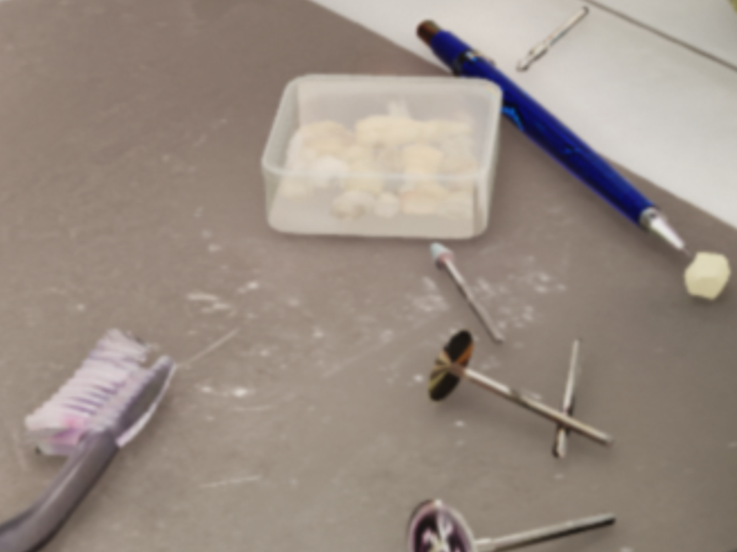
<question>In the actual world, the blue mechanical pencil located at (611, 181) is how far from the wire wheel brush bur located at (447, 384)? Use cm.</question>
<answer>9.5</answer>
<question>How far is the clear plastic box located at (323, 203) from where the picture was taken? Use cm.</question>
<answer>62.0</answer>
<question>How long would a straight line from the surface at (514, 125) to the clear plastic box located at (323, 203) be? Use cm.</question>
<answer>7.2</answer>
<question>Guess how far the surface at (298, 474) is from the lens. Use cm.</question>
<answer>53.7</answer>
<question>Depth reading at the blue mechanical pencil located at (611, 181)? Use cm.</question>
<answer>62.8</answer>
